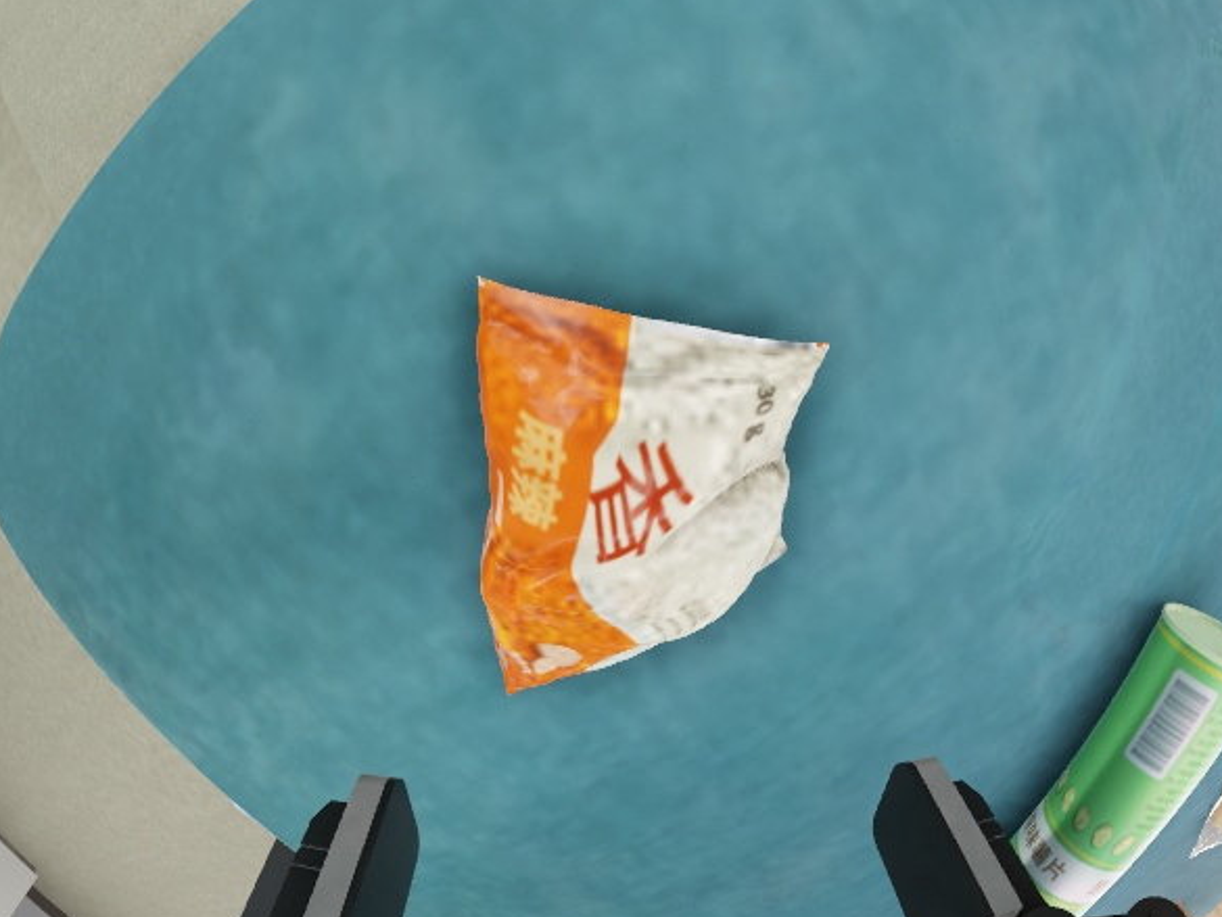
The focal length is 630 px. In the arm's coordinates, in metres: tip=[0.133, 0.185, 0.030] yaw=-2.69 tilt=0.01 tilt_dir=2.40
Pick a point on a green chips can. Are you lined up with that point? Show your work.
Green chips can: at (1068, 867)
Spot straight below the gripper: (634, 617)
Error right in the picture ≈ 0.219 m
Error up in the picture ≈ -0.167 m
Picture right, in the arm's axes = (cos(yaw), sin(yaw)) = (cos(-2.69), sin(-2.69)) = (-0.900, -0.436)
Picture up, in the arm's axes = (-sin(yaw), cos(yaw)) = (0.436, -0.900)
Move = error right × picture right + error up × picture up = 0.219 × (-0.900, -0.436) + (-0.167) × (0.436, -0.900) = (-0.270, 0.055) m
Goal = tip + move = (0.133, 0.185) + (-0.270, 0.055) = (-0.137, 0.240) m
Distance to move = √((-0.270)² + 0.055²) = 0.276 m
Lined up (within 0.02 m)? 0.276 ≥ 0.02, so no
